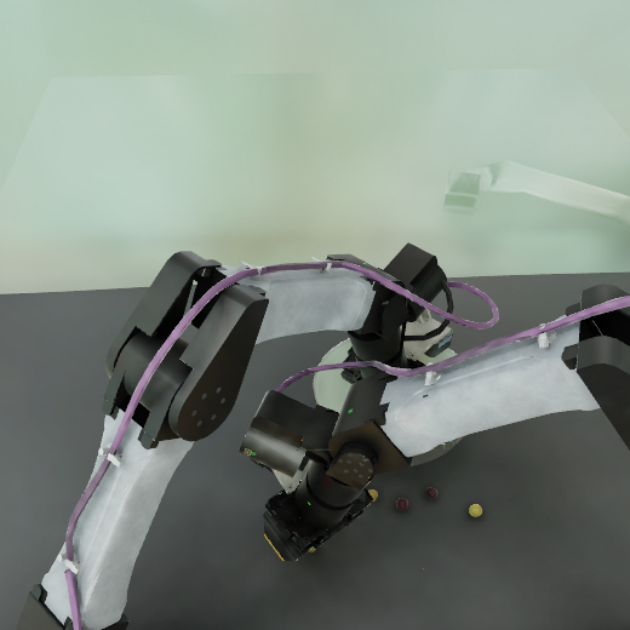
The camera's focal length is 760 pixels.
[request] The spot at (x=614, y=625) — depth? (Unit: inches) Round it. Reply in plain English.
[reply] It's about 33 inches away.
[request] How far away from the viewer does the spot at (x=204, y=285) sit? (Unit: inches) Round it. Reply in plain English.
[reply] The spot at (x=204, y=285) sits about 24 inches away.
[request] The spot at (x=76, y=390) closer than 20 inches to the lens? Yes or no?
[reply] No.
